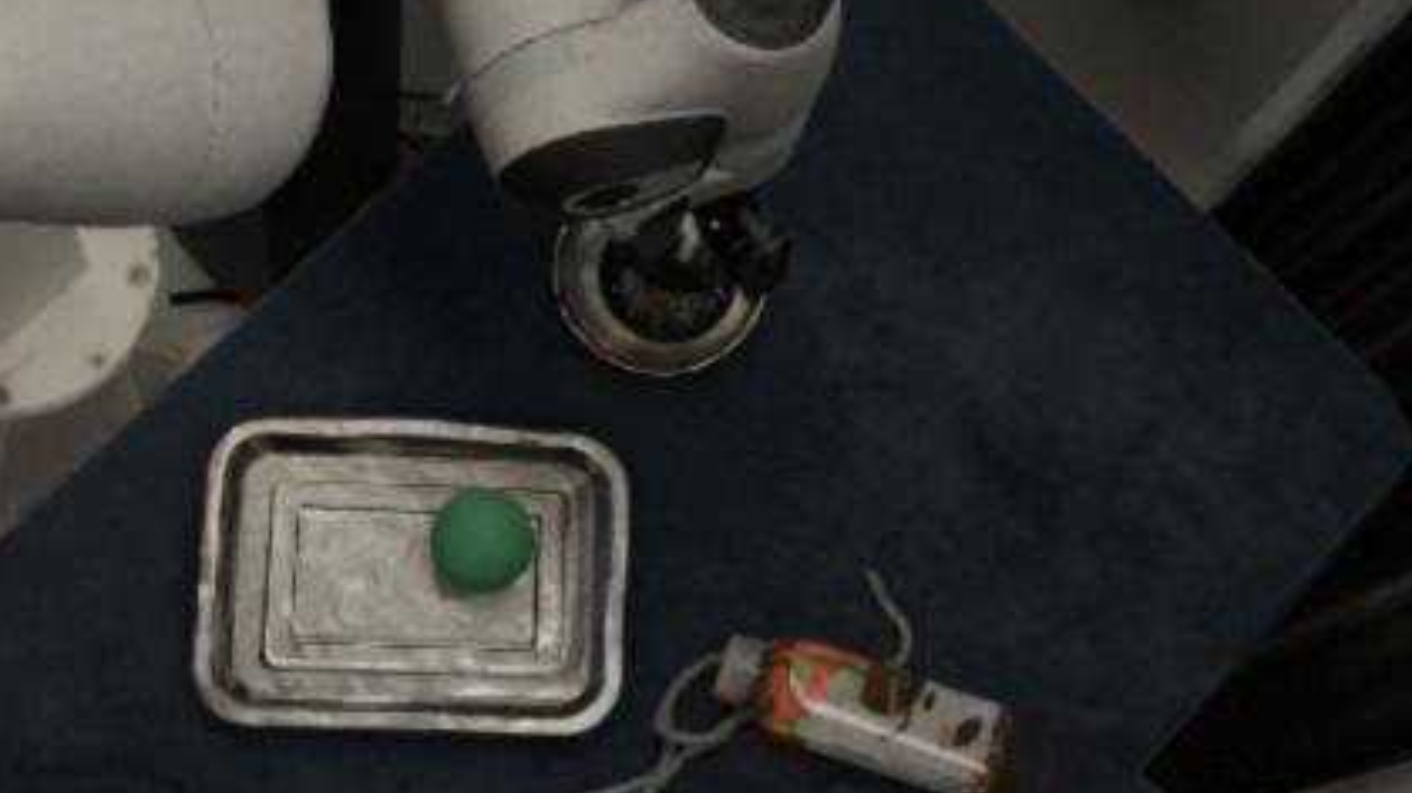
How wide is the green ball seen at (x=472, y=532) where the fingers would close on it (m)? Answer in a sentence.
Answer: The physical width of the green ball seen at (x=472, y=532) comes out to 0.06 metres.
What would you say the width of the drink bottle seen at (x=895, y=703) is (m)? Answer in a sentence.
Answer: A gripper closing on the drink bottle seen at (x=895, y=703) needs an opening of about 0.06 metres.
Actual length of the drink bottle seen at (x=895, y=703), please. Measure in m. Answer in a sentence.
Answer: The maximum extent of the drink bottle seen at (x=895, y=703) is roughly 0.16 metres.
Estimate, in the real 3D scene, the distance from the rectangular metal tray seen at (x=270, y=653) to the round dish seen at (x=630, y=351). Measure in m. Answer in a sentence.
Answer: The vector from the rectangular metal tray seen at (x=270, y=653) to the round dish seen at (x=630, y=351) has a length of 0.29 metres.
